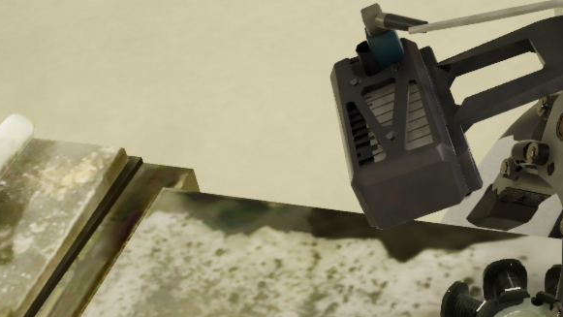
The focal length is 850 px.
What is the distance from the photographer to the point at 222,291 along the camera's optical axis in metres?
0.473

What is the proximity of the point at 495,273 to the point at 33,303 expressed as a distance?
26.0 cm

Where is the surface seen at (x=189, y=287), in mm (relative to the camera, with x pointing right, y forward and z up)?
(-51, 480, -72)

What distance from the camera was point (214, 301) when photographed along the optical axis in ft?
1.538

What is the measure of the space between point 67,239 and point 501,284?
0.259 metres

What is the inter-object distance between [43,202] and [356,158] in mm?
329

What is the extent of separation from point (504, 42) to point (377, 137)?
0.187 feet

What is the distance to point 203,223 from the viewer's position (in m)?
0.519

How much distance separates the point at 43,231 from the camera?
20.55 inches

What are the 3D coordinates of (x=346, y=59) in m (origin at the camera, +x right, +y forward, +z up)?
(0.023, 0.307, 0.036)

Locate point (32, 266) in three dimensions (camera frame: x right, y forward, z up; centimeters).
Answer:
(-14.5, 49.9, -6.2)

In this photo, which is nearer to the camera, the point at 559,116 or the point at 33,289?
the point at 559,116

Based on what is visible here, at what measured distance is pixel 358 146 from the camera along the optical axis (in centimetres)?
27.5

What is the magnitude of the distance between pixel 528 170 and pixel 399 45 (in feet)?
0.356

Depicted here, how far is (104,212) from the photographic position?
549 mm

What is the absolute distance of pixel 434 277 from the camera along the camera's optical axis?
0.455m

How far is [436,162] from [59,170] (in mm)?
366

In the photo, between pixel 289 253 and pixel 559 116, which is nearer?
pixel 559 116

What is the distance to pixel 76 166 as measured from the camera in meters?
0.568

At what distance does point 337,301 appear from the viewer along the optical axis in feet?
1.488
